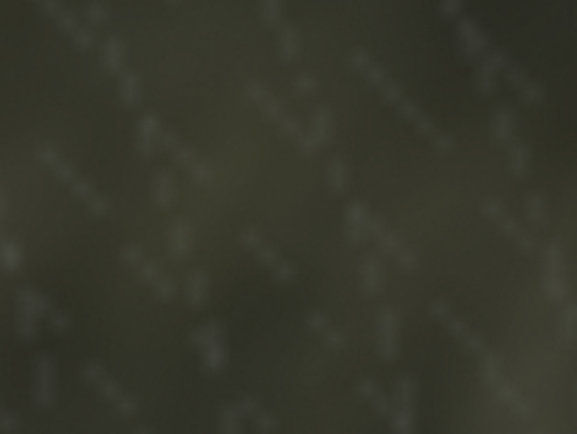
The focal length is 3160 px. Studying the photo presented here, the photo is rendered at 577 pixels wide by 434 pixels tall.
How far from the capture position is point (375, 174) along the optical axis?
1307 mm

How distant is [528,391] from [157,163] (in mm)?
253

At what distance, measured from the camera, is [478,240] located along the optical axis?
1355mm

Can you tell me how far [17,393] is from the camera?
127.3cm

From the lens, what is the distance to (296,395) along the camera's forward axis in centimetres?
134.9

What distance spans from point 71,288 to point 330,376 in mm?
146

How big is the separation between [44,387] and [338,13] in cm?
19.2

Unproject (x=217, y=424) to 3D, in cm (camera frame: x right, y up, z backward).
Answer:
(-3.0, -8.8, -133.5)

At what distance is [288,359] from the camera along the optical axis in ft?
4.383

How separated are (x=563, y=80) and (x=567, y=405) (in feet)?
0.583

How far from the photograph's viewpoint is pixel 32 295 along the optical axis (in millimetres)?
1251

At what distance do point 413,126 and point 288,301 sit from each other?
90mm

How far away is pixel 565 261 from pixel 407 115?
130mm

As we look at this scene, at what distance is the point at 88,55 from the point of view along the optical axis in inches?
47.43

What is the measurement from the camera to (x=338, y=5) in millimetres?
1251

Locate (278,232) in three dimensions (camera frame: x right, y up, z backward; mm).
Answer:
(-4, -6, -1297)

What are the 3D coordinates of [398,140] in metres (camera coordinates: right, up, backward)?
(0.046, 0.031, -1.303)

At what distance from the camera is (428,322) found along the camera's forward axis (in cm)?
136.5
